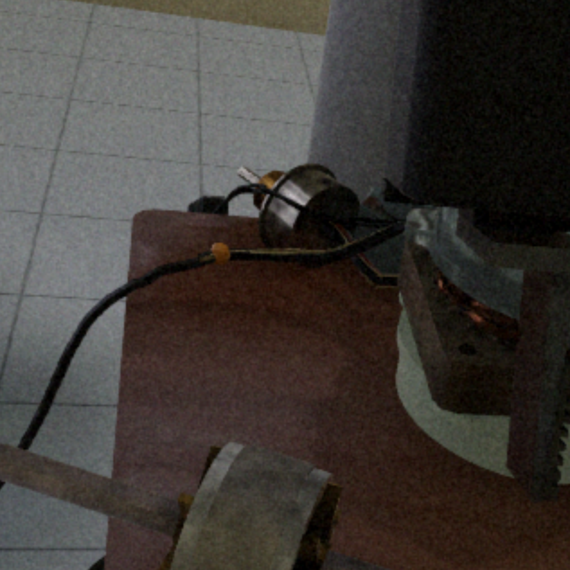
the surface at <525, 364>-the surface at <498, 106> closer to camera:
The surface at <498, 106>
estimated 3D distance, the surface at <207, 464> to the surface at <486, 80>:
14 centimetres
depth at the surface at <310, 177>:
50 centimetres
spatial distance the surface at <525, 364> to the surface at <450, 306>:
10 centimetres
